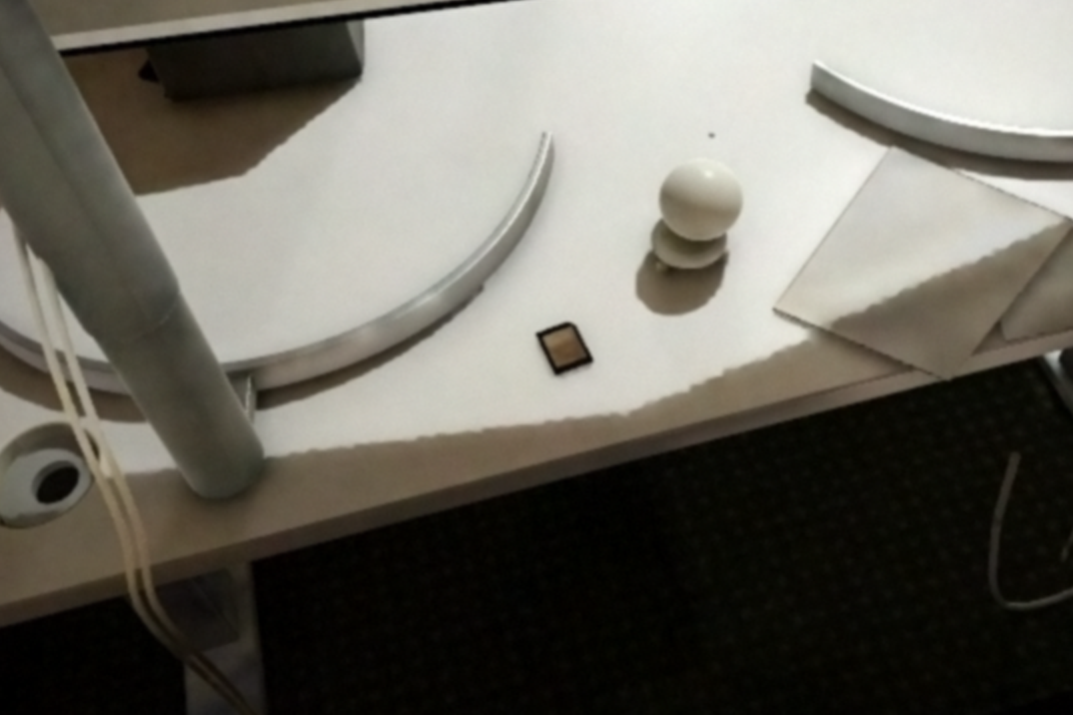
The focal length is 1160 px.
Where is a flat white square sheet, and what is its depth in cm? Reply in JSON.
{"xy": [965, 253], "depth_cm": 67.7}
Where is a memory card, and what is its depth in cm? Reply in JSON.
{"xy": [561, 359], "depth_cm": 66.1}
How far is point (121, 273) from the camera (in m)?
0.49
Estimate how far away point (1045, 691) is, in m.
1.28
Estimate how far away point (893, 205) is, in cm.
70.9
